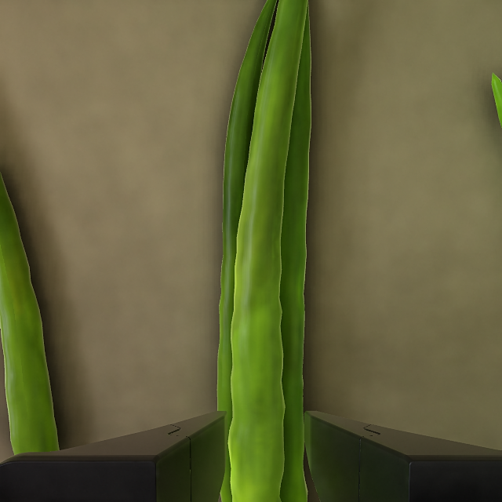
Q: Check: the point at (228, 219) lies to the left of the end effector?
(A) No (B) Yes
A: (B)
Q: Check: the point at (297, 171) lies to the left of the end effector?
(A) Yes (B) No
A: (B)
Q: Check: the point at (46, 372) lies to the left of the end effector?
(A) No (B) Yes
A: (B)
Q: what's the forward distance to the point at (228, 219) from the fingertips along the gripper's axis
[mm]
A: 16 mm
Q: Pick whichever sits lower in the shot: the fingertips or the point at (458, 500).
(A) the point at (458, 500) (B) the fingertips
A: (A)
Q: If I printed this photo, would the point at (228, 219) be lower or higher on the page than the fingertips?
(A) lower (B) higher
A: (B)
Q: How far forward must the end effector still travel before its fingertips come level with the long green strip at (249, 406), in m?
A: 0.008 m
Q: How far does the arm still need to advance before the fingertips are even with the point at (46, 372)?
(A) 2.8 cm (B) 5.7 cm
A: (A)
